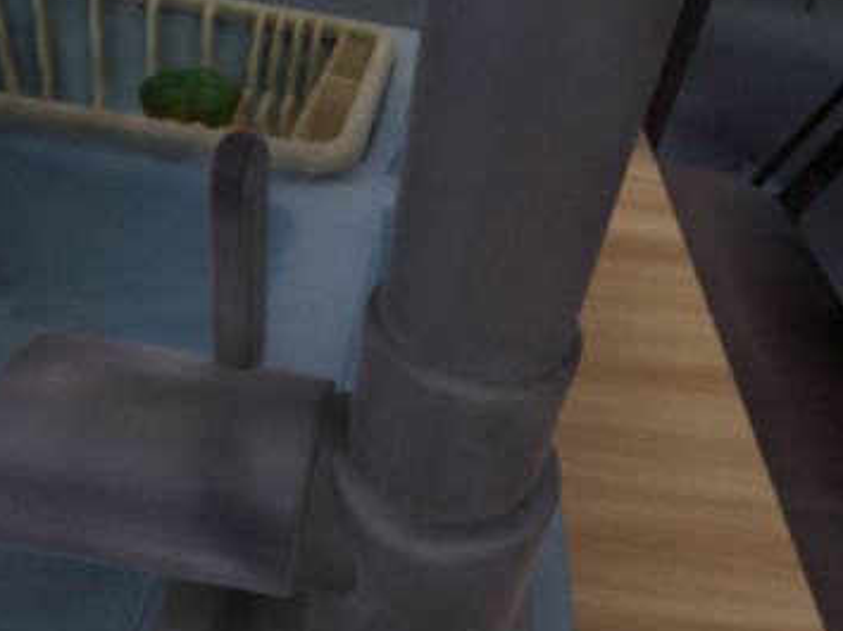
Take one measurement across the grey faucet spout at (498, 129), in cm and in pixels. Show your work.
Real size ≈ 1.8 cm
Edges: (410, 103), (628, 169)
Size in pixels = √((628 - 410)² + (169 - 103)²) = 228 px
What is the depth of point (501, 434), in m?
0.07
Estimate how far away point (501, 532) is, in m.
0.08
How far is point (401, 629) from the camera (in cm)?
8.4
